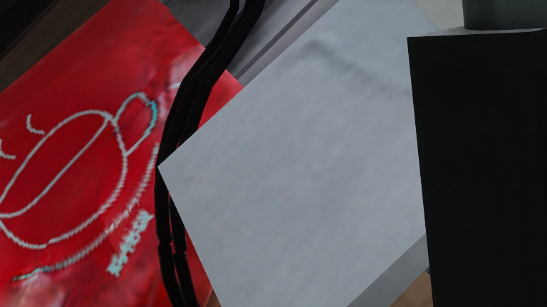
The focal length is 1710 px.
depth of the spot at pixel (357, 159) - 46.1 cm
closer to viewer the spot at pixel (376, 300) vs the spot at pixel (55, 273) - the spot at pixel (376, 300)
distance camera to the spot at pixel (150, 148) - 170.0 cm
